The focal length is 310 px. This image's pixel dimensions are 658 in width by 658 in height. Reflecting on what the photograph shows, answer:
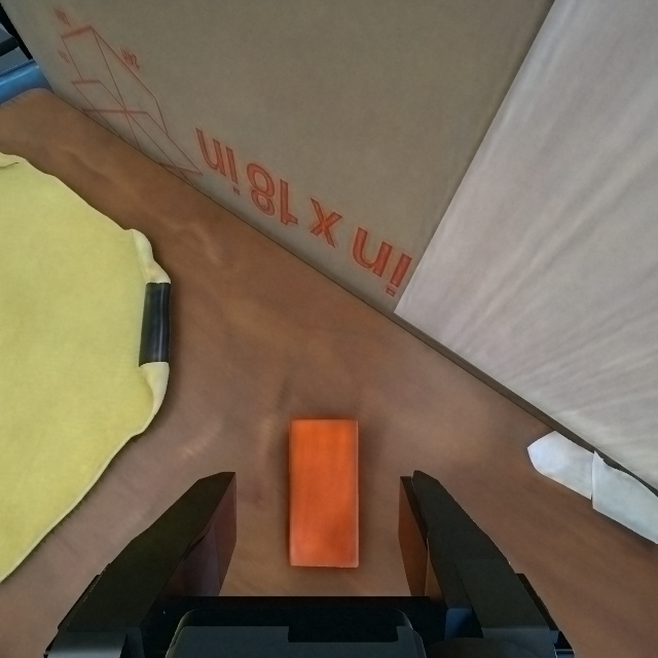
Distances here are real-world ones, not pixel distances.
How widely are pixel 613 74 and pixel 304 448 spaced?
0.143m

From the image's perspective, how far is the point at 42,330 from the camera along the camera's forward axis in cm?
17.3

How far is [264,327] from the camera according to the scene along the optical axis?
176mm

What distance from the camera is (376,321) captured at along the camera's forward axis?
0.580 feet

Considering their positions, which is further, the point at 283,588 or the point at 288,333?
the point at 288,333

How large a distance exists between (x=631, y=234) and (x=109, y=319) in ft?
0.753

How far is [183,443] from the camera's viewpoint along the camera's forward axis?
5.94 inches

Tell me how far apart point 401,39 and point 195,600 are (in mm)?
151

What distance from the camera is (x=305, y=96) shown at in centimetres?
11.9

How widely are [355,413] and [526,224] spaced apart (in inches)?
4.28

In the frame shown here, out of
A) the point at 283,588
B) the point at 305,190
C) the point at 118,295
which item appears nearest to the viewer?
the point at 283,588

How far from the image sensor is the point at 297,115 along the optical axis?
0.416 feet

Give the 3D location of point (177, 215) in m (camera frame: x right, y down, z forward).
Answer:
(-0.104, -0.078, 0.209)

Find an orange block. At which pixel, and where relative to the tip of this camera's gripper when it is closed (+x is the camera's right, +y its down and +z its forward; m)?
[328,506], offset (0.004, 0.019, 0.025)

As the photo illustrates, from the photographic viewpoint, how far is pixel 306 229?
17.5cm

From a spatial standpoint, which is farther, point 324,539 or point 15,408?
point 15,408

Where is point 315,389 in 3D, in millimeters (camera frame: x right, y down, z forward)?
(-7, 32, 161)

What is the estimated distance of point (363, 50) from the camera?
0.313 ft
